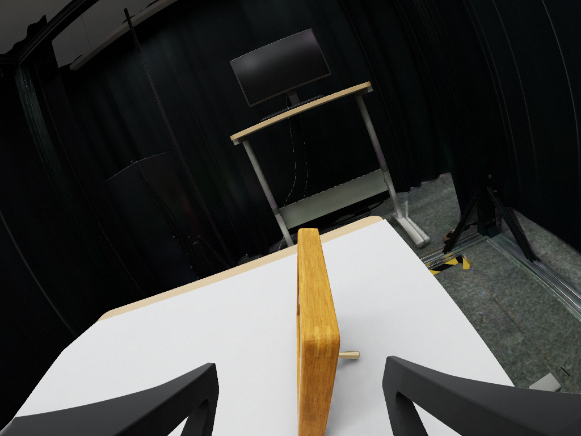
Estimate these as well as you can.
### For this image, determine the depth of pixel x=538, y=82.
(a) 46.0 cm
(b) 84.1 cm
b

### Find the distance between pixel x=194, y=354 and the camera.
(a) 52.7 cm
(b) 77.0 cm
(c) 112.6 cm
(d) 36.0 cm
d

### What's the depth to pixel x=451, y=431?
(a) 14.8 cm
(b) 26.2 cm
a

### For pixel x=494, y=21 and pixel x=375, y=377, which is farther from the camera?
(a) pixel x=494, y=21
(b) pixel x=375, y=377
a

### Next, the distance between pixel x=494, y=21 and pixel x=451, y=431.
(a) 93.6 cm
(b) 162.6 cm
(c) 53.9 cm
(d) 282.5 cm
b

